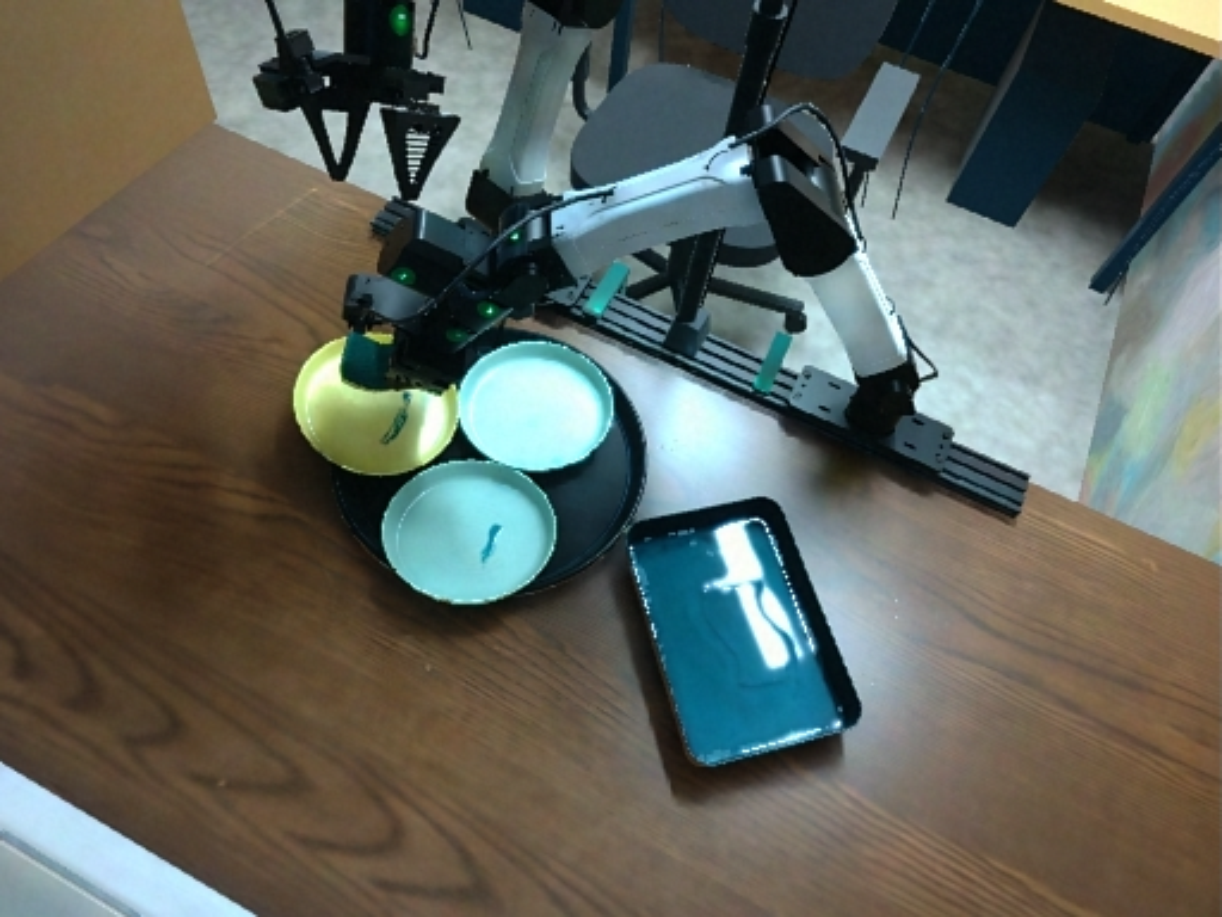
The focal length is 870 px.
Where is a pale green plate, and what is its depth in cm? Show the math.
Position in the image: (426, 538)
Edge pixels: (381, 532), (556, 532)
Span in pixels = 556 - 381 = 175 px
True span ~ 18.6 cm
Distance = focal length * true span / span in pixels = 870 * 18.6 / 175 = 92.5 cm
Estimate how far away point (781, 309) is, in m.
2.06
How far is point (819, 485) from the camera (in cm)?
104.7
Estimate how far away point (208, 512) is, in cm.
95.4
